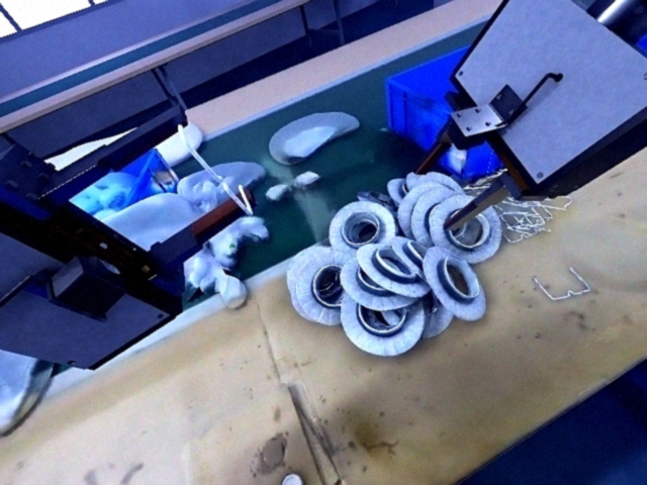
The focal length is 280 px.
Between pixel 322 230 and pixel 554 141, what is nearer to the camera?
pixel 554 141

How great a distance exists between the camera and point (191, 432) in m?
0.424

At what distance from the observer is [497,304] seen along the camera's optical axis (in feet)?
1.463

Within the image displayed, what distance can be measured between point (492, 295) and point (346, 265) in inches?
9.45

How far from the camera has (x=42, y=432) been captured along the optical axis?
476mm

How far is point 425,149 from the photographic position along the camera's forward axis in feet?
2.403

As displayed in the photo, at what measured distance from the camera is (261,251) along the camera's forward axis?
25.54 inches

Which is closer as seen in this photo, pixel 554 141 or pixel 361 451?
pixel 554 141

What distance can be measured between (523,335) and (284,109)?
1.093 m

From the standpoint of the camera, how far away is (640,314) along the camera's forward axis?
393 millimetres

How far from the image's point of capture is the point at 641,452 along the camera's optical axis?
2.633 feet

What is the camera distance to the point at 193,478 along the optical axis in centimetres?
37.5

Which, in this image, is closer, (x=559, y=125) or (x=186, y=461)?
(x=559, y=125)

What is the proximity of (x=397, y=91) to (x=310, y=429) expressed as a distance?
30.39 inches

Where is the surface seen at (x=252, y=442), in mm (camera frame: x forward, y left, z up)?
(387, 97, -272)

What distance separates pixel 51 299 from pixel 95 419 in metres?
0.503

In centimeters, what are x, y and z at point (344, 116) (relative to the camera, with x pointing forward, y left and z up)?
(95.3, -7.0, 42.3)
